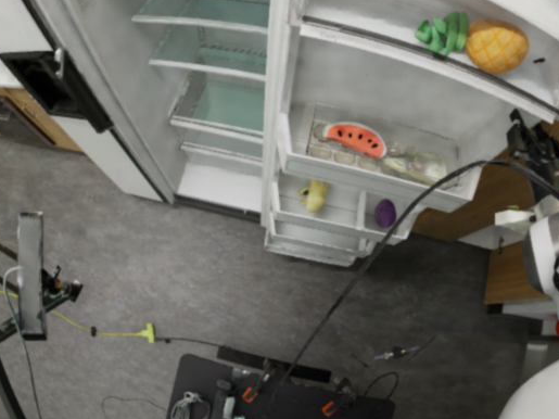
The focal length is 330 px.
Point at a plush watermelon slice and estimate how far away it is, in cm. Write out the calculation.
Location: (352, 138)
Opposite edges: (328, 124), (386, 148)
Apparent size = √((386 − 328)² + (148 − 124)²) = 63 px
Actual size ≈ 12.5 cm
Depth = focal length × actual size / apparent size = 330 × 12.5 / 63 = 65.5 cm
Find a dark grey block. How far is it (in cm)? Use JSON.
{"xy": [221, 410], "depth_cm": 71.8}
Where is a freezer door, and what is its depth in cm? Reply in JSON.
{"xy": [58, 64], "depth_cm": 59.4}
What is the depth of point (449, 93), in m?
0.547
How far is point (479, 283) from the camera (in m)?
1.851
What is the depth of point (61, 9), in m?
0.522
